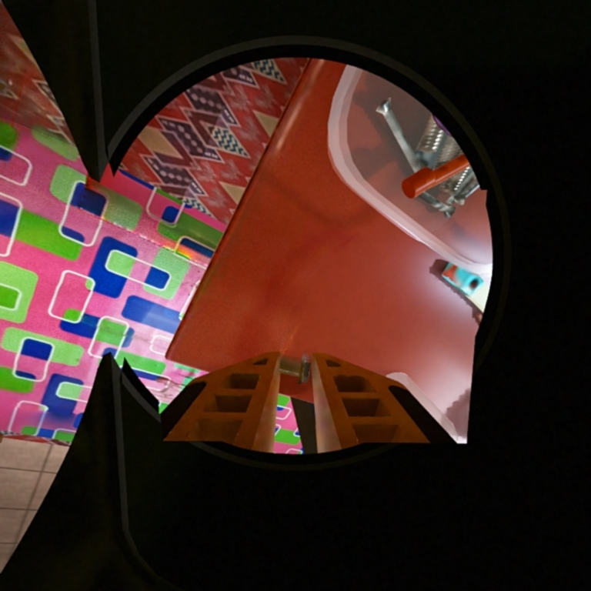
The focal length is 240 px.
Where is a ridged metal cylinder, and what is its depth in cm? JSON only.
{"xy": [429, 141], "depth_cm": 11.3}
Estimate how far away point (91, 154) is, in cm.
1.3
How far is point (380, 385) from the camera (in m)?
0.073
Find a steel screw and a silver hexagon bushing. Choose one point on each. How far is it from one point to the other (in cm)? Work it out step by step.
Steel screw: pixel (406, 147), depth: about 11.8 cm
Silver hexagon bushing: pixel (291, 362), depth: about 10.1 cm
Difference across the image: about 11.7 cm
Depth difference = 11.8 - 10.1 = 1.7 cm
Straight-line distance = sqrt(difference across the image^2 + depth difference^2) = sqrt(11.7^2 + 1.7^2) = 11.8 cm
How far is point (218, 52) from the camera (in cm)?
1.2
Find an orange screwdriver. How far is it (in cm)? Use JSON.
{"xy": [439, 175], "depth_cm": 11.3}
